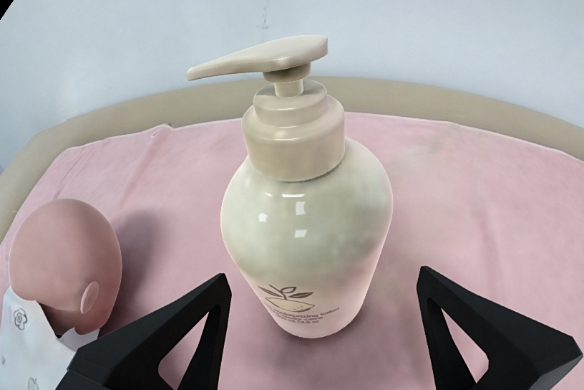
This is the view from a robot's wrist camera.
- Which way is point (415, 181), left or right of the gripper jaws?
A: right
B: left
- A
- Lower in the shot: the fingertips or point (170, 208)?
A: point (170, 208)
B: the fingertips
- B
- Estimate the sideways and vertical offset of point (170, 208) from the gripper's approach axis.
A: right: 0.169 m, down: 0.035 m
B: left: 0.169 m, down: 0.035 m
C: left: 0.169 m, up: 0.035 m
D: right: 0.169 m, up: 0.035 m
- B
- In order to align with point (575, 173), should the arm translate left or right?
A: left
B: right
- B
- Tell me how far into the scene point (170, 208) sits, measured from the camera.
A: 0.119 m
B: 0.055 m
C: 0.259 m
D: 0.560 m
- C
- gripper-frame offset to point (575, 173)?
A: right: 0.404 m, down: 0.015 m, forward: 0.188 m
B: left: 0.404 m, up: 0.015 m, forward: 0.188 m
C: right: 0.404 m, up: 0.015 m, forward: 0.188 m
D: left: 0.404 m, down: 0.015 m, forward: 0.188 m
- C
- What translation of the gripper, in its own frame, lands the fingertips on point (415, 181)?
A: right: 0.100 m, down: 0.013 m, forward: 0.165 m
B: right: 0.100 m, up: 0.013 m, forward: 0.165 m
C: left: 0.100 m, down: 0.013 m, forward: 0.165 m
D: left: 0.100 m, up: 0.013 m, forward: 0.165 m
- A
